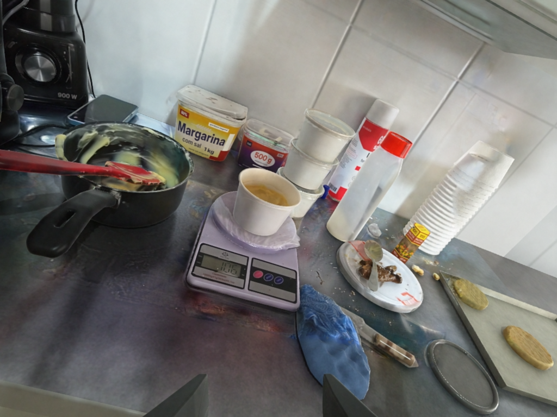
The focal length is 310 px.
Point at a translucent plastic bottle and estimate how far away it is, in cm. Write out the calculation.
Pixel: (360, 196)
Endpoints: (338, 238), (390, 153)
Apparent span = √((390 − 338)² + (238 − 153)²) = 100 px
Real span ≈ 19.3 cm
Distance = focal length × real span / apparent span = 310 × 19.3 / 100 = 59.8 cm
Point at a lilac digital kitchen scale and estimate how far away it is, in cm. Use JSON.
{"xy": [226, 268], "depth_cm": 42.4}
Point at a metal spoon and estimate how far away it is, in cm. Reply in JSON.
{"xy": [372, 247], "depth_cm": 62.1}
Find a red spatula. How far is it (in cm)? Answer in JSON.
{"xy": [43, 164], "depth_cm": 30.7}
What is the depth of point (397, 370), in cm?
42.1
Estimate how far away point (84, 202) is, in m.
0.299
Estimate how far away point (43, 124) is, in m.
0.560
